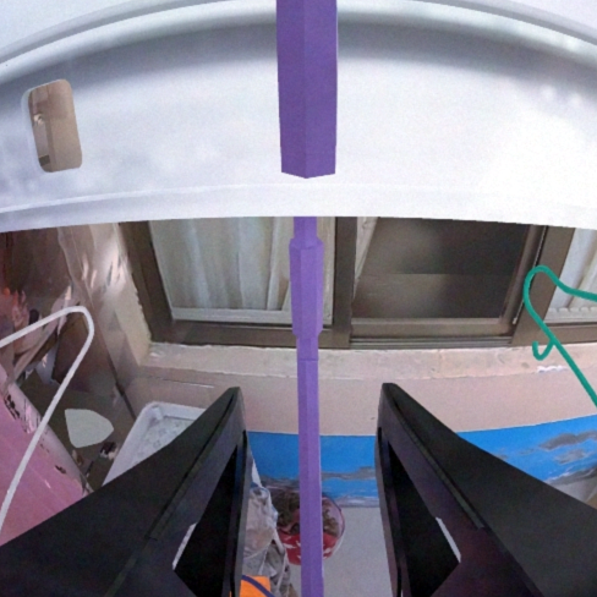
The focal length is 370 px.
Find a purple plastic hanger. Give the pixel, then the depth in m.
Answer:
(315, 32), 0.024 m

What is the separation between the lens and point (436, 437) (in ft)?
0.209

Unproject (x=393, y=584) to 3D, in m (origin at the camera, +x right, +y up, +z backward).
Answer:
(0.022, -0.069, -0.068)

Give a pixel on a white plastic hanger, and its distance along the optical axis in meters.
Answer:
(49,411), 0.277 meters

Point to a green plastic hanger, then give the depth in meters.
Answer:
[535,348], 0.297 meters

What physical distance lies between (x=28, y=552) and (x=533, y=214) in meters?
0.100

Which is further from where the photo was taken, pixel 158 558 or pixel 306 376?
pixel 306 376

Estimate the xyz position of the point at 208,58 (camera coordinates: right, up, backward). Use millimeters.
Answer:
(-16, 41, -52)

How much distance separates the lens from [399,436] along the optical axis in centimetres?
7.2

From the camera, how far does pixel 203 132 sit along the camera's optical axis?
60 millimetres

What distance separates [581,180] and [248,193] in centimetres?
7.0

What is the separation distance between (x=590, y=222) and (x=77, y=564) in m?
0.107

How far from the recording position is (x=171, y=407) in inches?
24.86

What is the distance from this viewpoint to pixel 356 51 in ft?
0.166

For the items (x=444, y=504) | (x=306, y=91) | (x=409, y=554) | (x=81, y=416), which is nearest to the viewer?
(x=306, y=91)

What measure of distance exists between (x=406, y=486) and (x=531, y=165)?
0.257 feet

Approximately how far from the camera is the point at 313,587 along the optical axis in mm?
67

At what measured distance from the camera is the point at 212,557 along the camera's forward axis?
70 millimetres

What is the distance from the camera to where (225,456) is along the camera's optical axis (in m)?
0.072

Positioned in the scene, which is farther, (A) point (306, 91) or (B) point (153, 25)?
(B) point (153, 25)
